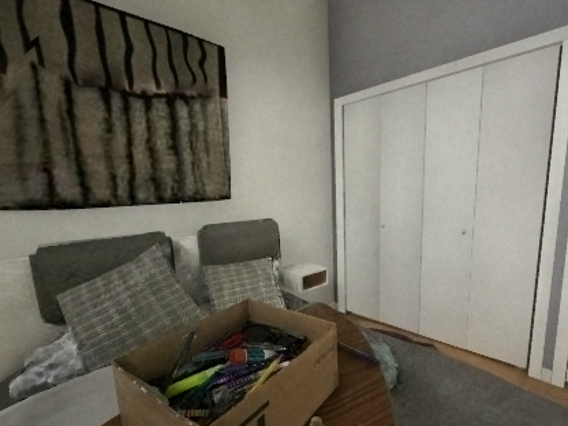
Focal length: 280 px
As for the sunglasses seen at <254, 336> and the pen seen at <186, 343>, the farther away is the sunglasses.
For point <287, 388> versus point <141, 205>, the deeper object is point <141, 205>.
The distance between the lens and point <30, 359> is 52.1 inches.
Relative to the camera, point <393, 373> sits at a depth of 41.7 inches.
